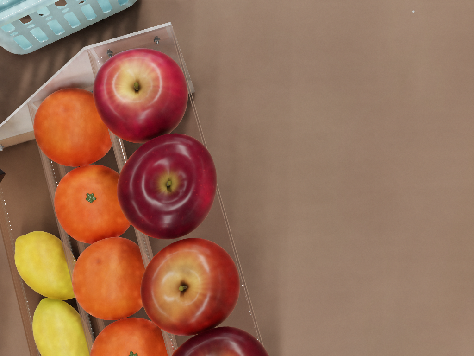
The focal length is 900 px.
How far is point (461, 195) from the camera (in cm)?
96.3
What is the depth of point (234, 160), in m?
0.983
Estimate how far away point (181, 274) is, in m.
0.698
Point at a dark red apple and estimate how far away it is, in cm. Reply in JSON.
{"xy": [165, 178], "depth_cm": 71.6}
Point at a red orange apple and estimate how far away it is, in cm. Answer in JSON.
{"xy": [194, 284], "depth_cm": 69.4}
